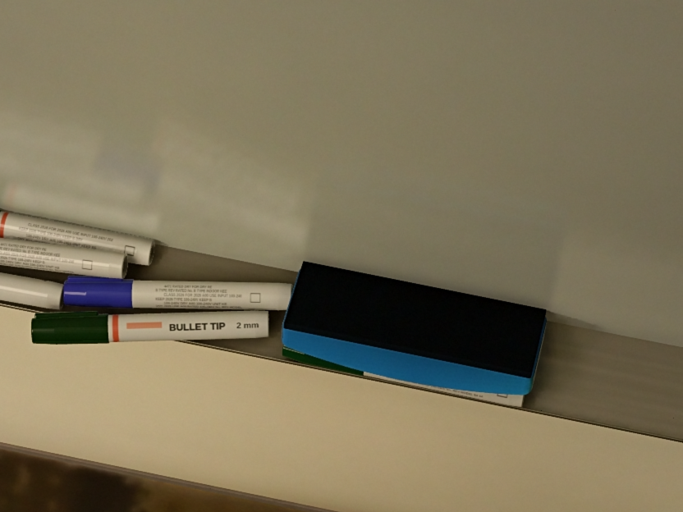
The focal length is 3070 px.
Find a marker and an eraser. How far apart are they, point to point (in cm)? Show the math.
Marker: pixel (204, 326), depth ≈ 182.4 cm
Eraser: pixel (506, 364), depth ≈ 177.3 cm
Offset in the image plane ≈ 17.7 cm
Depth offset = 182.4 - 177.3 = 5.1 cm
Distance = √(offset in the image plane² + depth offset²) = √(17.7² + 5.1²) = 18.4 cm
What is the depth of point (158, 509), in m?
2.650
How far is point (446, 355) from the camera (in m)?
1.776
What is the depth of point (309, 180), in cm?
165.7
